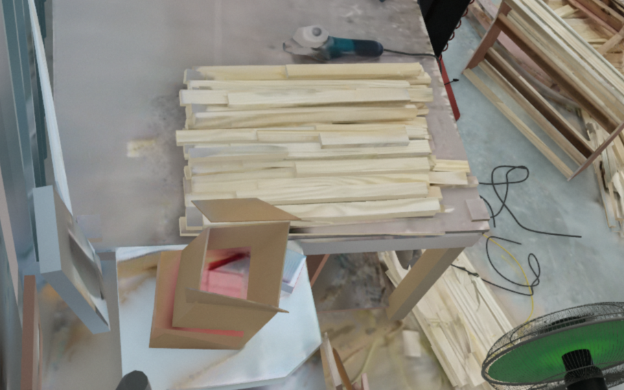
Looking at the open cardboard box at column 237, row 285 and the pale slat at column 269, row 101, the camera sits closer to the open cardboard box.
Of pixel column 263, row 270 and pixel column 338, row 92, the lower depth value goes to pixel column 263, row 270.
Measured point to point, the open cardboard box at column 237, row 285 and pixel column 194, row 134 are 0.5 metres apart.
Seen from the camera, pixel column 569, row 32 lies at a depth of 3.2 metres.
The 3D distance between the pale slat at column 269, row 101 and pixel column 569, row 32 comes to 1.6 metres.
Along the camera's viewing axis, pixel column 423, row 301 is 3.0 metres out.
